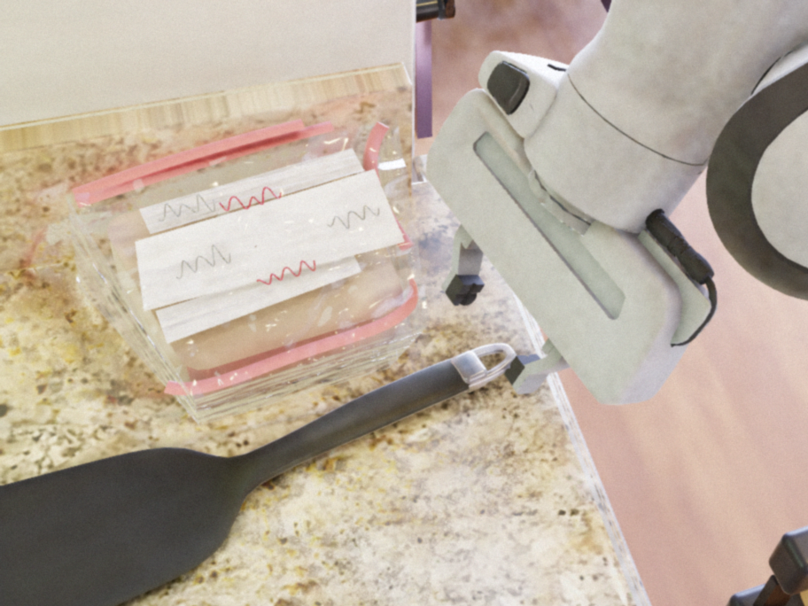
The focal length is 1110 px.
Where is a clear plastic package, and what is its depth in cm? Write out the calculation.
Position in the image: (328, 247)
Endpoints: (102, 315), (414, 221)
Size in pixels = sqrt((414 - 102)^2 + (315 - 221)^2) = 326 px
Physical size ≈ 19.9 cm
Depth = focal length * physical size / size in pixels = 1110 * 19.9 / 326 = 67.8 cm
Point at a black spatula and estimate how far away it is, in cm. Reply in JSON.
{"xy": [105, 529], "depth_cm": 60.5}
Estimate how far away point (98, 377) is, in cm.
67.5
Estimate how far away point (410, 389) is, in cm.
66.0
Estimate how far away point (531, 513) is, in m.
0.631
